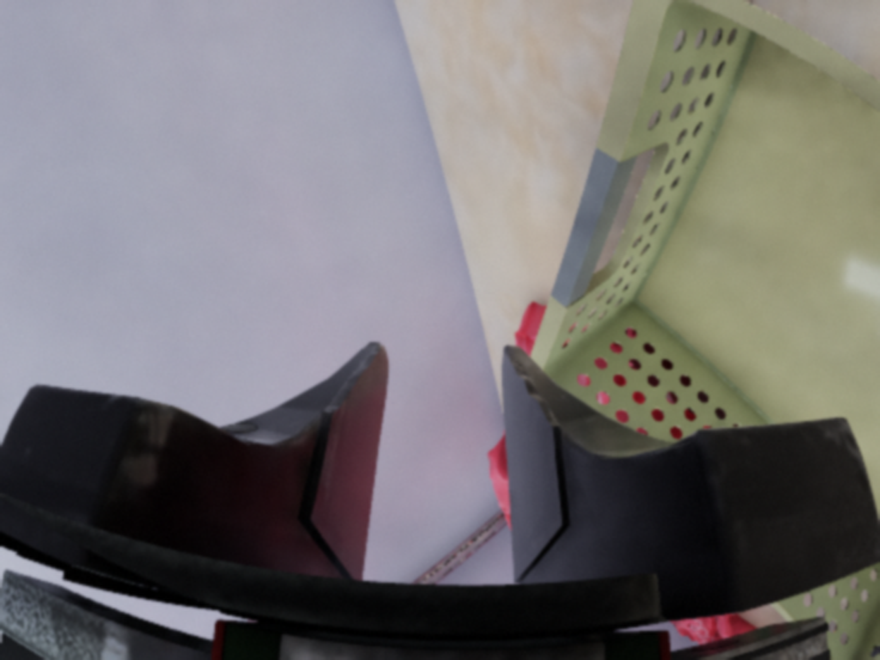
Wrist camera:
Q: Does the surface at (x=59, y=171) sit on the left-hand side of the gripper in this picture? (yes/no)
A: Yes.
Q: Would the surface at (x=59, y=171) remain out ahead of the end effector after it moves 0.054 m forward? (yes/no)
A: Yes.
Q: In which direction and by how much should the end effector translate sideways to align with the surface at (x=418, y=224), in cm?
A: 3 cm left or so.
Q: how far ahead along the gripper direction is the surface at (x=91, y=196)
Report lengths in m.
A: Close to 0.12 m.
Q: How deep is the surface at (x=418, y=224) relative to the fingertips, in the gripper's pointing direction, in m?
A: 0.22 m or so.
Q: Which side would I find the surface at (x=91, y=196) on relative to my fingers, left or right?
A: The answer is left.
